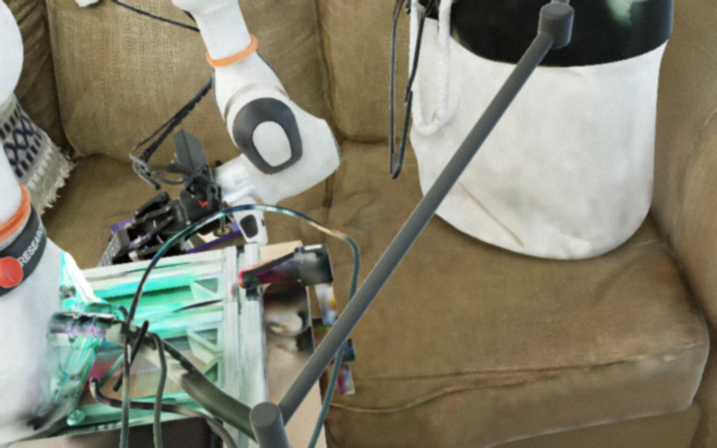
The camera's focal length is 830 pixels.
Question: Of the spot at pixel <668, 253> and the spot at pixel <485, 26>, which one is farther from the camera?
Answer: the spot at pixel <668, 253>

Question: Let me know whether the spot at pixel <583, 299> is farther from the camera than 220 cm. (Y/N)
Answer: N

Question: What depth would a depth sensor at the camera report for the spot at pixel <686, 175>? In cm, please. Round it.
Answer: 120 cm

Question: Report the point-to-point distance between the spot at pixel <456, 367> and the spot at pixel <668, 253>. In cm, please. Round it.
Answer: 39 cm

Question: What is the distance between the spot at pixel <443, 158> and the spot at pixel <583, 299>, measured point to point? In cm, please. Round it.
Answer: 29 cm

